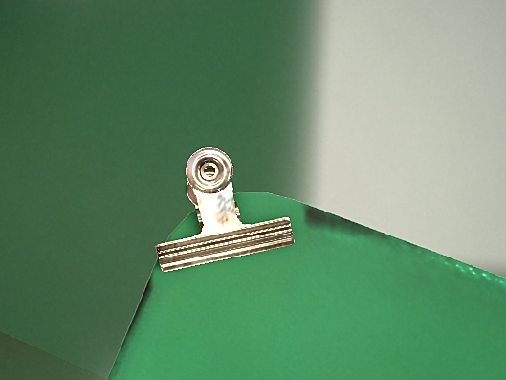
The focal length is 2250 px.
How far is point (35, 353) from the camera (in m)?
2.070
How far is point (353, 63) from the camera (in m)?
2.137
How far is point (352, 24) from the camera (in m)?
2.147
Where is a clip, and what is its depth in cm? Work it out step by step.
Position in the image: (216, 239)
Edge pixels: (204, 148), (227, 259)
Size in the image = √((227 − 204)² + (259 − 148)²) = 113 px
Actual size ≈ 6.3 cm
Depth = focal length × actual size / size in the image = 2250 × 6.3 / 113 = 125.4 cm
